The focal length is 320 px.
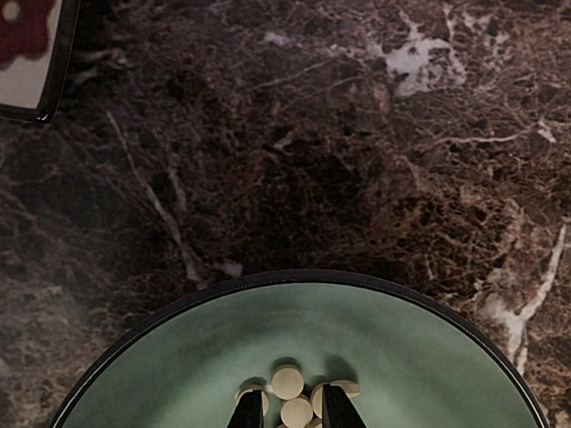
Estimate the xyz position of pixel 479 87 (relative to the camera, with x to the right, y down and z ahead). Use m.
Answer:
(0.080, -0.052, 0.134)

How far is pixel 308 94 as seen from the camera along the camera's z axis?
13.0 cm

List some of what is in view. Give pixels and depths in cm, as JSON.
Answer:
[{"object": "pill", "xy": [289, 379], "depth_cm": 11.8}]

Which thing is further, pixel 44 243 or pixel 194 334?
pixel 44 243

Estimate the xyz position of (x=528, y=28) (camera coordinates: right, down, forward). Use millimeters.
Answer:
(101, -77, 134)

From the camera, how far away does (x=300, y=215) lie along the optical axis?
0.433 ft

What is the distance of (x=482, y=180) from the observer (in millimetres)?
136

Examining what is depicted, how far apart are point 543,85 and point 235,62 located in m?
0.13

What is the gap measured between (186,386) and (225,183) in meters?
0.07

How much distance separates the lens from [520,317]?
139 millimetres

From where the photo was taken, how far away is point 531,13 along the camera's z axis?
13.4 centimetres

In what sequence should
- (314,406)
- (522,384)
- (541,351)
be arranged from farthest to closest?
(541,351) → (314,406) → (522,384)

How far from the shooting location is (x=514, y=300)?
0.454 ft

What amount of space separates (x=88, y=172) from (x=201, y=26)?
2.85 inches

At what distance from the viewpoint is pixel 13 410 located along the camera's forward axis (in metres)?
0.13

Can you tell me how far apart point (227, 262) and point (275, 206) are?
0.098ft

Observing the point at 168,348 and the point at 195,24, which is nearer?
the point at 168,348

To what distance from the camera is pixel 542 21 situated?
135mm
